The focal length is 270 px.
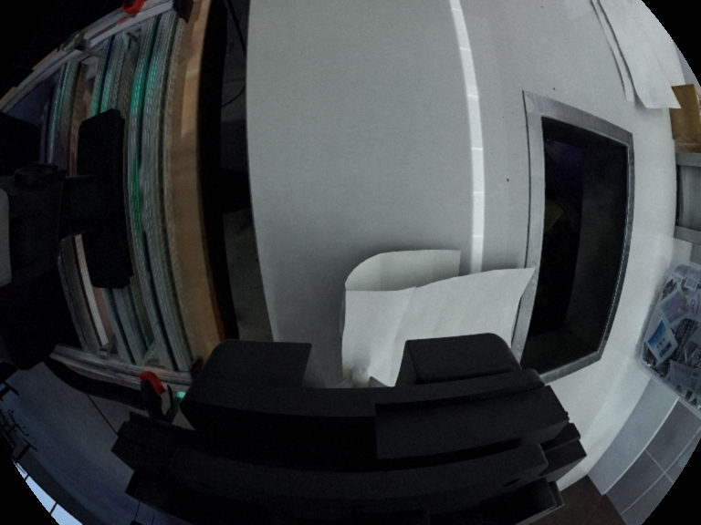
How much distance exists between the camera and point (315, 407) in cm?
3.3

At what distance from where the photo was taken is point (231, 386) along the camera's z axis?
0.035m

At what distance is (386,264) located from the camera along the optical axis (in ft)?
0.542

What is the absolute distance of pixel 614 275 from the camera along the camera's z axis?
21.1 cm

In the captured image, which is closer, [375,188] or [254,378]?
[254,378]

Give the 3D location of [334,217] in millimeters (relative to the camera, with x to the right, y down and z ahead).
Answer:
(-10, -29, 170)

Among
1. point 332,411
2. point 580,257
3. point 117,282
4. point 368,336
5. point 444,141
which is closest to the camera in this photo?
point 332,411

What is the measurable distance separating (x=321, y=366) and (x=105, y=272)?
0.874 ft

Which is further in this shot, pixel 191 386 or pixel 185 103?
pixel 185 103

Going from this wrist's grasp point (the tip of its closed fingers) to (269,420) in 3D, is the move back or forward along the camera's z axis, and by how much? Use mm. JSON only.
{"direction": "back", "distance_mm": 115}

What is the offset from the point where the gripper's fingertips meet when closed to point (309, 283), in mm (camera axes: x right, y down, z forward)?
(-33, -57, 33)

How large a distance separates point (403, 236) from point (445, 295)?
0.157 ft

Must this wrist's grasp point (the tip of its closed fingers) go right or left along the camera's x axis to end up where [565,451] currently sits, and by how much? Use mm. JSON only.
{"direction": "right", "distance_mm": 28}

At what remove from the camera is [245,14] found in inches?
29.48

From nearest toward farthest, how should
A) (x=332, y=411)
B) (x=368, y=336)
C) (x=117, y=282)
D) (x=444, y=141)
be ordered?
(x=332, y=411)
(x=368, y=336)
(x=444, y=141)
(x=117, y=282)

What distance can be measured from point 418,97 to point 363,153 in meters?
0.056

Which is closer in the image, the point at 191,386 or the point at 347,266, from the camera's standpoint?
the point at 191,386

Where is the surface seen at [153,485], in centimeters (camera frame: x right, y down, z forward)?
(-3.1, 3.5, 2.4)

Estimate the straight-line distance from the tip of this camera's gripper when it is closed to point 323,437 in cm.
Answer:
11.8

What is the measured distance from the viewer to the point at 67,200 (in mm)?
140

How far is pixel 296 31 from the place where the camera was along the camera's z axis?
5.25 inches

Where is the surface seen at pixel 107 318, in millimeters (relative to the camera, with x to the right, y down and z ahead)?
(-363, 84, 282)

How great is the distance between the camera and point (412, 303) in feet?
0.494

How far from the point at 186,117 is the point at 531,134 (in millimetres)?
334

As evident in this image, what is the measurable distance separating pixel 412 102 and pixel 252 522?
0.652 ft

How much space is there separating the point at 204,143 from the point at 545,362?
1.549 feet

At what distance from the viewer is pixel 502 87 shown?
0.494ft
